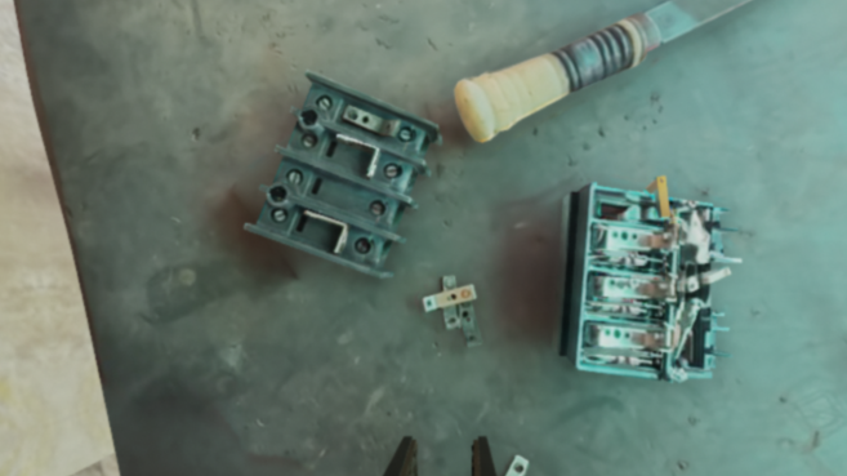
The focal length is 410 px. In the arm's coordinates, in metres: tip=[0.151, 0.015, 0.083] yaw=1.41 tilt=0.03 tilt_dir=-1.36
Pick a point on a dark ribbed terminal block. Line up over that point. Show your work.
Dark ribbed terminal block: at (375, 204)
Where the gripper would land: (450, 433)
Gap right in the image ≈ -0.038 m
Gap up in the image ≈ 0.123 m
Image right, in the arm's axes = (cos(yaw), sin(yaw)) = (cos(1.41), sin(1.41)) = (0.160, 0.987)
Image up, in the arm's axes = (-sin(yaw), cos(yaw)) = (-0.987, 0.160)
Move = gap right × image right + gap up × image up = -0.038 × (0.160, 0.987) + 0.123 × (-0.987, 0.160) = (-0.127, -0.018) m
Goal = tip + move = (0.151, 0.015) + (-0.127, -0.018) = (0.024, -0.003) m
Distance to move = √((-0.127)² + (-0.018)²) = 0.128 m
Lined up already (within 0.02 m)? 0.128 ≥ 0.02, so no
